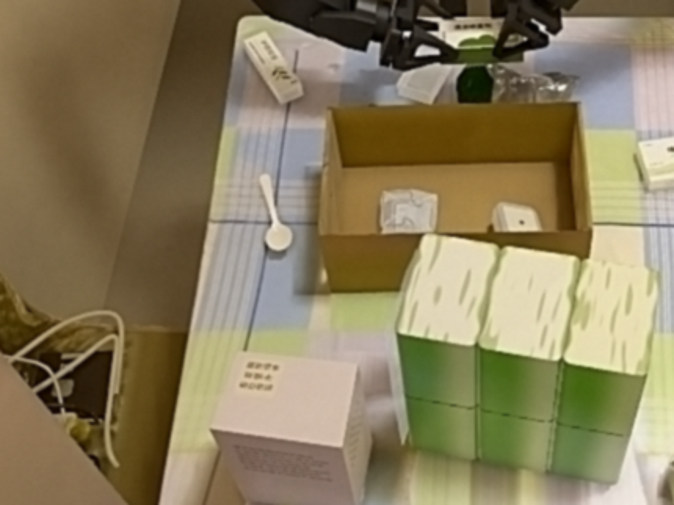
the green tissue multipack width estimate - 271 mm.
